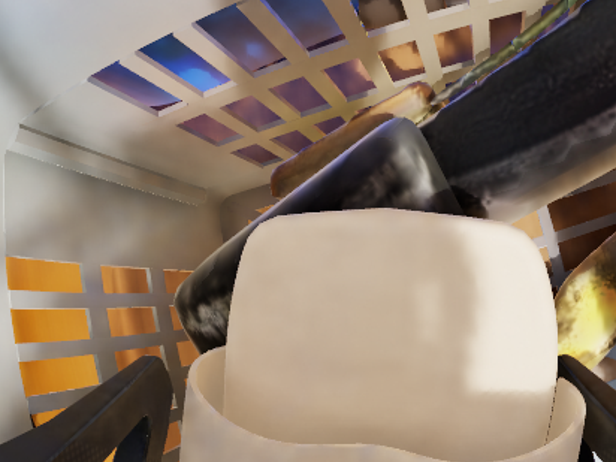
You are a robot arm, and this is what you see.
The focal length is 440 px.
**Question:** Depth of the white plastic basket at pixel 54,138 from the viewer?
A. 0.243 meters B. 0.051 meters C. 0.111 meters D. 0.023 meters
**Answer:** C

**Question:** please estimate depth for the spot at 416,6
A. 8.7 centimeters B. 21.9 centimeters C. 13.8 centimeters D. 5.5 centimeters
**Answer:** A

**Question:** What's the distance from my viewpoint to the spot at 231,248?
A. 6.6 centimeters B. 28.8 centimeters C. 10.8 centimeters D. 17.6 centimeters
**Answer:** C

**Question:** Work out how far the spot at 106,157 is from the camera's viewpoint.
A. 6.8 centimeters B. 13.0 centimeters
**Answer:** B

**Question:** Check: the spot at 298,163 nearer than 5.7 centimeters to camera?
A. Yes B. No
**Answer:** B

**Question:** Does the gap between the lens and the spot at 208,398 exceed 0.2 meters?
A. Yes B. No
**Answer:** B

